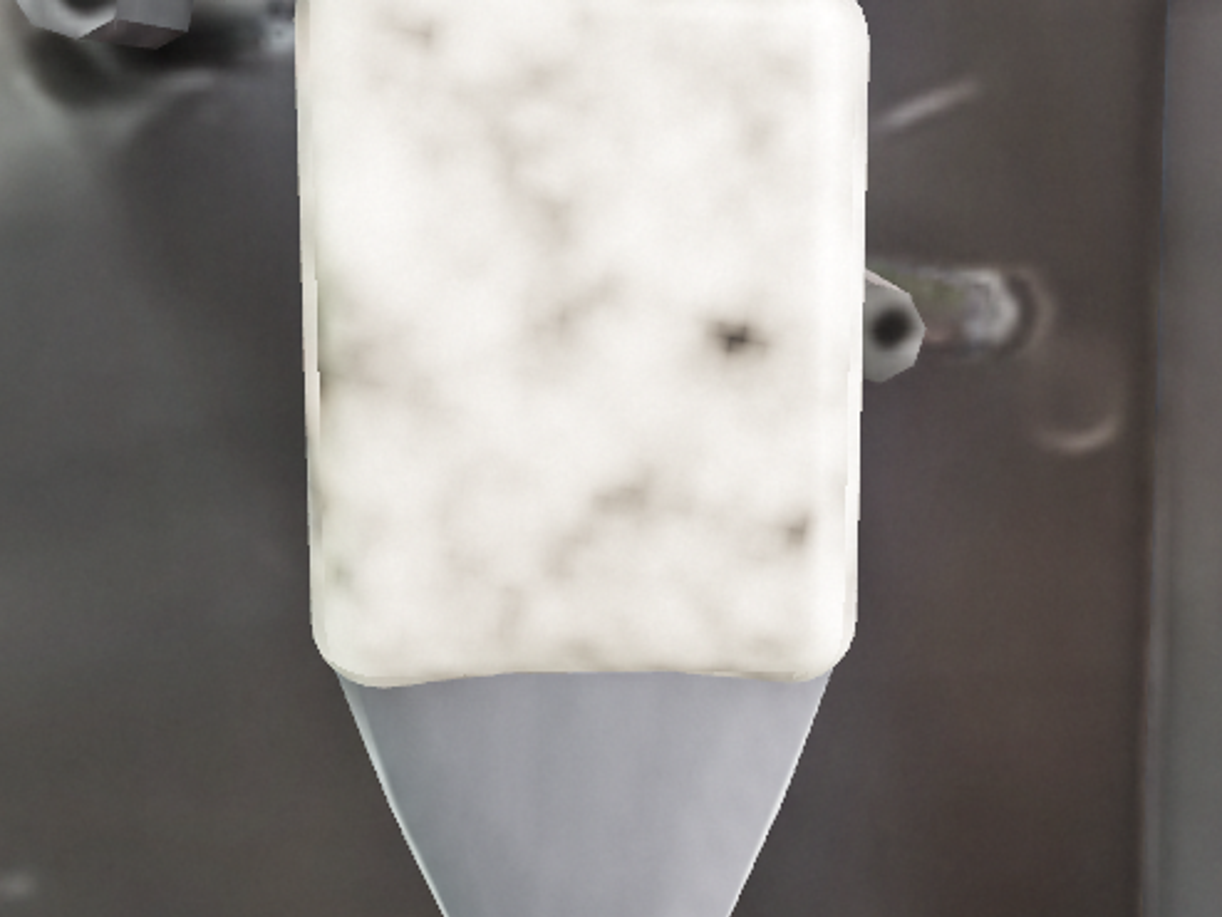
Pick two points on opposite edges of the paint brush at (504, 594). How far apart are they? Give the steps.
True span ≈ 2.3 cm
Opposite edges: (310, 594), (855, 594)
Span in pixels = 855 - 310 = 545 px
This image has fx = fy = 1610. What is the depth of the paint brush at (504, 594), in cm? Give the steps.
Distance = focal length · true span / span in pixels = 1610 · 2.3 / 545 = 6.8 cm
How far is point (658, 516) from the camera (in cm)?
6.9
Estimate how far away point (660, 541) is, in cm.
6.9
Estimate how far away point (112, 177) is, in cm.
11.1
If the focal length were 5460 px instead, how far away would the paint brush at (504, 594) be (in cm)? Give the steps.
Distance = focal length · true span / span in pixels = 5460 · 2.3 / 545 = 23.0 cm
